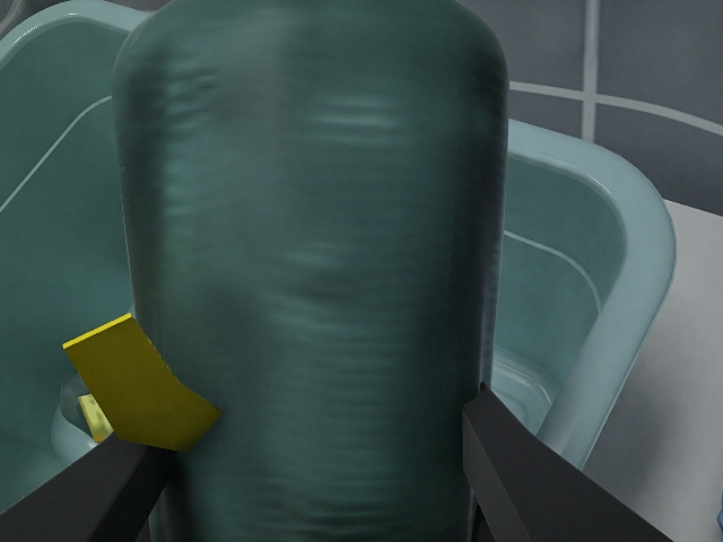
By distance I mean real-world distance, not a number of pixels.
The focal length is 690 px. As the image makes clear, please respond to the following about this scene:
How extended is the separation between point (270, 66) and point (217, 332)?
36 millimetres

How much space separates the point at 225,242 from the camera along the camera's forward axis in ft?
0.30

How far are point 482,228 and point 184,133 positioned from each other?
0.147ft

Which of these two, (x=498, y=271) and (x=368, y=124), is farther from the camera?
(x=498, y=271)

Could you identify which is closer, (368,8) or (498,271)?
(368,8)

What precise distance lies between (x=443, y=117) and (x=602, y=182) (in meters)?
0.13

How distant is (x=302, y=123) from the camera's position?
8.8cm

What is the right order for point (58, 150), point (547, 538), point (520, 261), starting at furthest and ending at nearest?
point (58, 150)
point (520, 261)
point (547, 538)

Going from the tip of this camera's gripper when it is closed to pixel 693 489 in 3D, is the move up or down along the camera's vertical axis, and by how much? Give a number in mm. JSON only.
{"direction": "down", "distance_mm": 81}

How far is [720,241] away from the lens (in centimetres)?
37.7

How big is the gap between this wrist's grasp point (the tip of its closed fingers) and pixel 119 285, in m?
0.33

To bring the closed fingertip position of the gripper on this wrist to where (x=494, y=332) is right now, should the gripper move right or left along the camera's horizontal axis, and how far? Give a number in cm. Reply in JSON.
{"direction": "right", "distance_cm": 3.0}

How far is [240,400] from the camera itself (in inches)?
3.66

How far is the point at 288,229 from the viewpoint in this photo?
89 mm

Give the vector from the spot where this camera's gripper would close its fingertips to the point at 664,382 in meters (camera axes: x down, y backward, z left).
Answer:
(0.036, -0.221, -0.159)

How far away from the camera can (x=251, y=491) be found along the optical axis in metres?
0.09

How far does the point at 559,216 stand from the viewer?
0.780 feet

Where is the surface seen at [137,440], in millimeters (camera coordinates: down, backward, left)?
(22, -90, 30)

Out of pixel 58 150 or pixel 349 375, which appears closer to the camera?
pixel 349 375

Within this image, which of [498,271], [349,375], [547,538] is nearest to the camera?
[547,538]

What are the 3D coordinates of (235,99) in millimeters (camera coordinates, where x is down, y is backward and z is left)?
(-22, -89, 16)

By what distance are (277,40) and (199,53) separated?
1.1 cm

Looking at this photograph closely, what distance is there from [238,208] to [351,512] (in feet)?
0.14

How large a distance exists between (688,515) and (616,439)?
4.4 cm

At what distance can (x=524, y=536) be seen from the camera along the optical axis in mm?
73

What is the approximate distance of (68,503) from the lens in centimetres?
7.9

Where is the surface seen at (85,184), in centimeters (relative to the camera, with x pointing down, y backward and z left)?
(-4.8, -37.9, 15.4)
